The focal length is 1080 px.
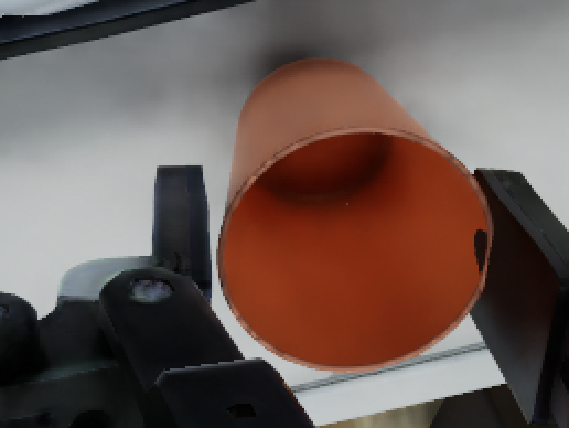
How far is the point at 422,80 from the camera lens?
8.19 inches

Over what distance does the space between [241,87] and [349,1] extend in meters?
0.026

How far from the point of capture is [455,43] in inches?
8.10

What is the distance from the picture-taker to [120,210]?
0.213 meters

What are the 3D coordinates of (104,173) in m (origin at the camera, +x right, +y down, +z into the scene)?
(-0.035, -0.008, 0.209)

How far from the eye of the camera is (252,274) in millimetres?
182

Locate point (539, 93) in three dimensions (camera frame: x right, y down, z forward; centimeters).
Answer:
(4.8, -2.3, 21.2)

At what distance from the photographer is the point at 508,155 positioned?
0.217 meters

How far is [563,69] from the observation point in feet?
0.690

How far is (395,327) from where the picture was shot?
178 mm

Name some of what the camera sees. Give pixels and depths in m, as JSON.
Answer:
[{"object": "orange cup", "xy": [420, 259], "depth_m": 0.186}]

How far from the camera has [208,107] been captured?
205mm
